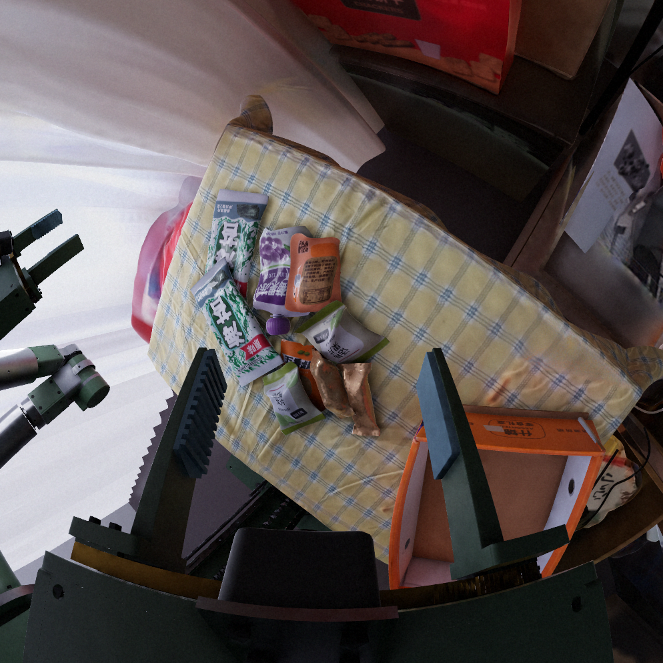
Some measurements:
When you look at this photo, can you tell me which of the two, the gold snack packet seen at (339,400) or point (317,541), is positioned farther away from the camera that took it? the gold snack packet seen at (339,400)
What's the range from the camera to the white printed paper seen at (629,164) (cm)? 28.9 centimetres
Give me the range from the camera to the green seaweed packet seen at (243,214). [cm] 36.9 centimetres
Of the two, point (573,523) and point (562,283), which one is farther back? point (562,283)
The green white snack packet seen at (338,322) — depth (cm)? 33.3 centimetres
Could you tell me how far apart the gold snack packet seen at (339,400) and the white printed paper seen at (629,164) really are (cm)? 52.6 centimetres
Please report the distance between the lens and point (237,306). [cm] 38.4 centimetres
